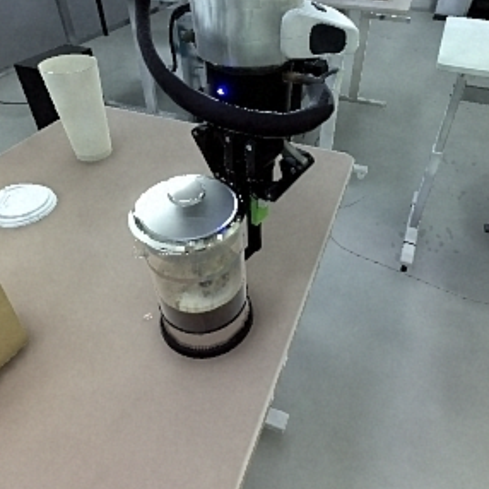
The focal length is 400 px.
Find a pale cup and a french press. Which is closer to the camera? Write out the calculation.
Pale cup: at (84, 135), depth: about 66.4 cm
French press: at (211, 327), depth: about 39.3 cm
Comparison: 39.3 < 66.4
Answer: french press
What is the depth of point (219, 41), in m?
0.293
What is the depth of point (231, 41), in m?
0.290
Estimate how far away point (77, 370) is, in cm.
40.4
